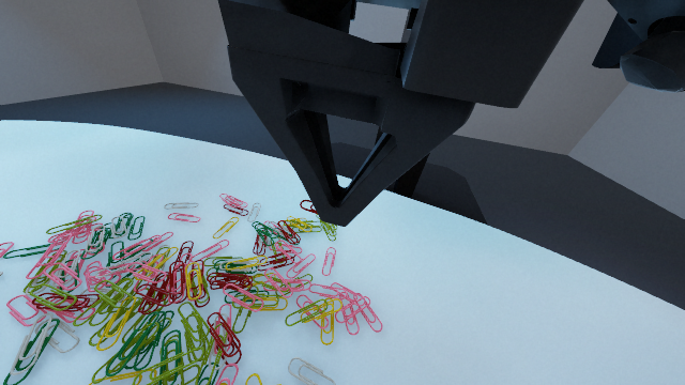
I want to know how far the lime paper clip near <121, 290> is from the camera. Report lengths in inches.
4.9in

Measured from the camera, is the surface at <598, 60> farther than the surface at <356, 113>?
yes

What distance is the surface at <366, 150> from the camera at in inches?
35.7in

